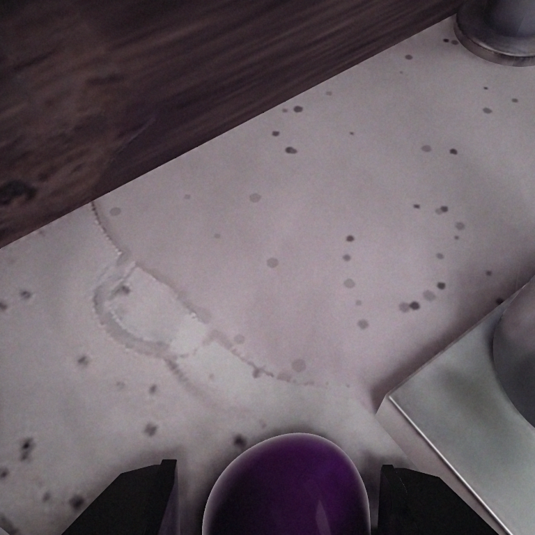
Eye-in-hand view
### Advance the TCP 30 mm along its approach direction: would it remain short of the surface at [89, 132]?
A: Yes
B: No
A: Yes

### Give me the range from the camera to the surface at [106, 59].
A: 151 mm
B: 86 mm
A: 151 mm

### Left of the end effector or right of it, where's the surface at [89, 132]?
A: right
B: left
B: left

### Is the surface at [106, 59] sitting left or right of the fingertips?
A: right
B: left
B: left

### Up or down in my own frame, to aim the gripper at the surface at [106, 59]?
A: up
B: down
A: up

